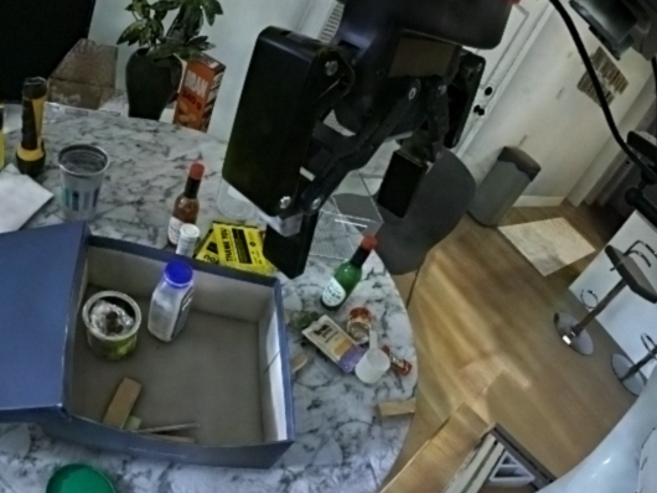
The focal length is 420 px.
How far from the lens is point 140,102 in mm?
1105

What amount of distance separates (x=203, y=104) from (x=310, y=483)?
990 mm

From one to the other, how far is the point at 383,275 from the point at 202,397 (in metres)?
0.534

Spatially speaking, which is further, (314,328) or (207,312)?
(314,328)

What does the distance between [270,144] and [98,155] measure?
698 mm

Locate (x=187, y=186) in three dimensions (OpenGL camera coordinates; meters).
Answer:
(-0.241, 0.099, -0.684)

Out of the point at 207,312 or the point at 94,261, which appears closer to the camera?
the point at 94,261

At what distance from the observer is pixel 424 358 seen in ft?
6.256

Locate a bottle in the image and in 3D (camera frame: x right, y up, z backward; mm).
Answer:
[164, 315], at (-232, -99, -559)

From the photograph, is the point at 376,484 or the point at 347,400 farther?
the point at 347,400

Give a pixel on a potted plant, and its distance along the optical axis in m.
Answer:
(160, 83), 1.063 m

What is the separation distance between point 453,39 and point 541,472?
73.2cm

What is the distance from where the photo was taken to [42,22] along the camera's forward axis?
0.864m

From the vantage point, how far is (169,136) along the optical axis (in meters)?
1.021

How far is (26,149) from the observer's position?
66.2 cm

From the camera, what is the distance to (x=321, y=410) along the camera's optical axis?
0.640m

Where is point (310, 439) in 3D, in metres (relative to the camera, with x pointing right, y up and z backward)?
(-0.030, -0.292, -0.593)

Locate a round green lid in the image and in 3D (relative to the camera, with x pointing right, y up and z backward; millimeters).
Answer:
[71,487], at (-313, -296, -387)

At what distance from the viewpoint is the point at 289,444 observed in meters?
0.464

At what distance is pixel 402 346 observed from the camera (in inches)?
32.42
